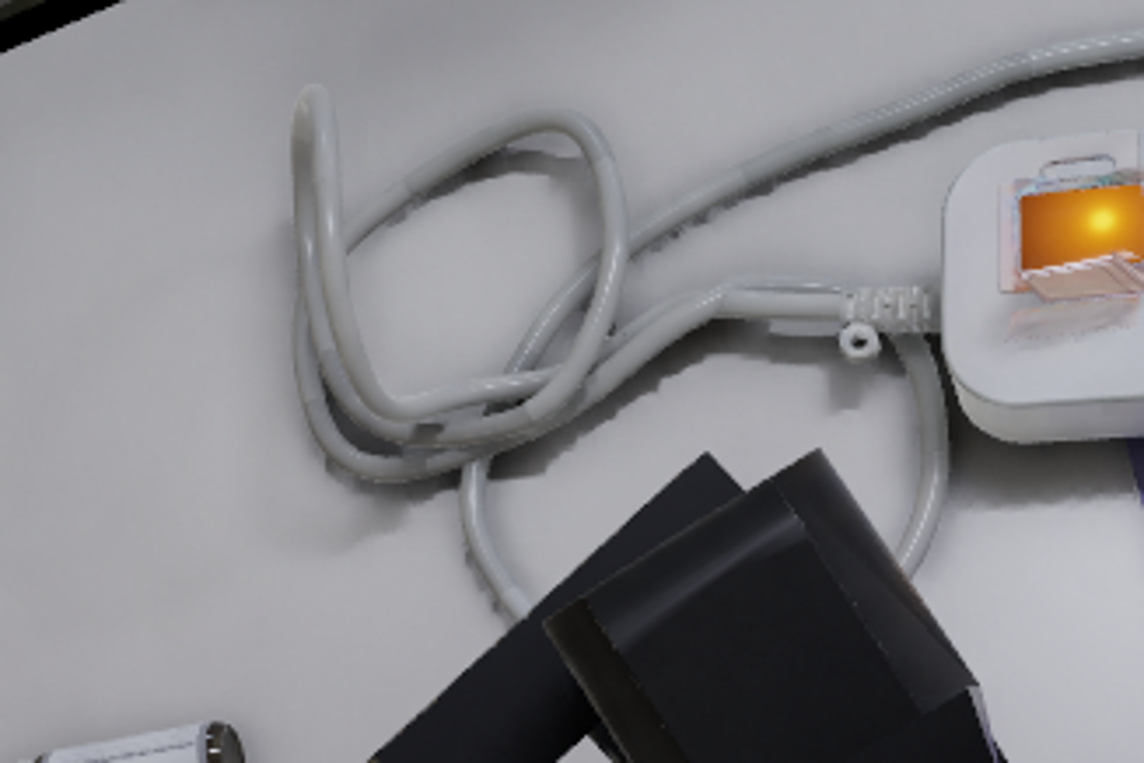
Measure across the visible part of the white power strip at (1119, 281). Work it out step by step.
Physical span ≈ 8.1 cm
Edge pixels: (1111, 129), (1129, 437)
Span in pixels = √((1129 - 1111)² + (437 - 129)²) = 309 px
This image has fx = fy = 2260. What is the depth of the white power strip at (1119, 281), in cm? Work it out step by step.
Depth = focal length · physical span / span in pixels = 2260 · 8.1 / 309 = 59.2 cm
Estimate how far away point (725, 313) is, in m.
0.648
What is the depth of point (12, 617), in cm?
73.0
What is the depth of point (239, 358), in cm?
72.0
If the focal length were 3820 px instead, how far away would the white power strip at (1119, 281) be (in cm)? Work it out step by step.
Depth = focal length · physical span / span in pixels = 3820 · 8.1 / 309 = 100.1 cm
